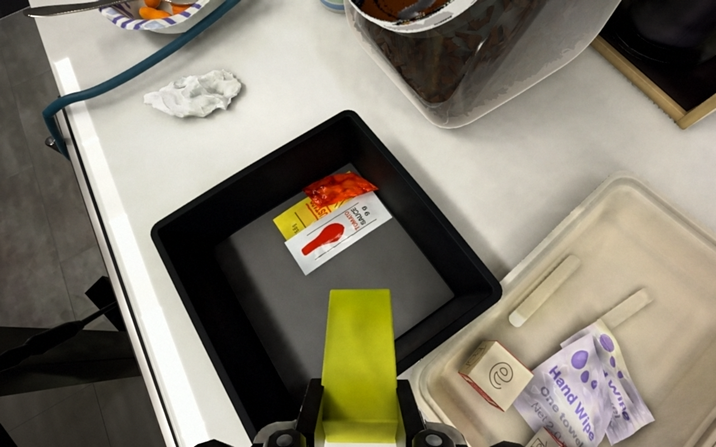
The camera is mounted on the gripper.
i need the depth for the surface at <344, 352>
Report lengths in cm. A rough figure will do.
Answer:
~14 centimetres
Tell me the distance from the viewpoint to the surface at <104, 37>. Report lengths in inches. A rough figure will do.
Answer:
~15 inches
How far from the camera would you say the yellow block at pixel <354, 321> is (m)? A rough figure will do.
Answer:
~0.15 metres
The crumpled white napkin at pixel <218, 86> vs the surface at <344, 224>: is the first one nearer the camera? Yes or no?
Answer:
no
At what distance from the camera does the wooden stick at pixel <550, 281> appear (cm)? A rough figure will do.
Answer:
~25 centimetres
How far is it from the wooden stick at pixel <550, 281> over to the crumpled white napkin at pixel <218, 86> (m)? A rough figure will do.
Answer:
~0.34 metres
